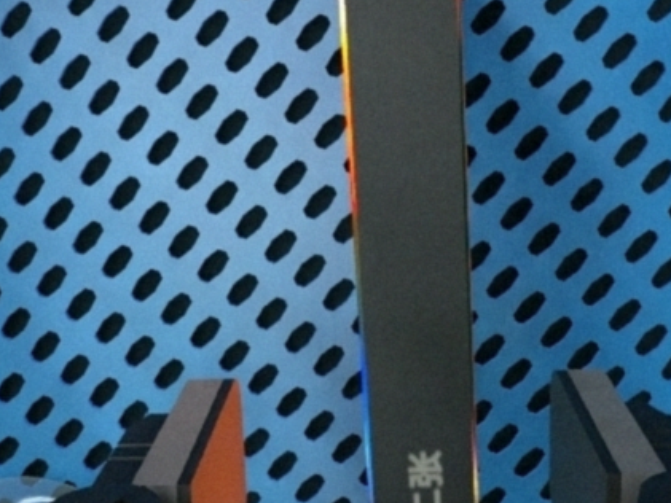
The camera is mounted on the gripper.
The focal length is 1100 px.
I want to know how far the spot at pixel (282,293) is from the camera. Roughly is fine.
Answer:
around 22 centimetres
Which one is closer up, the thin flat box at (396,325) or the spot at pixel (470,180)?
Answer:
the thin flat box at (396,325)
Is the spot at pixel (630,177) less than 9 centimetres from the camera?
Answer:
nope
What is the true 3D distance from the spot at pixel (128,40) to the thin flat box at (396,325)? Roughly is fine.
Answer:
around 11 centimetres
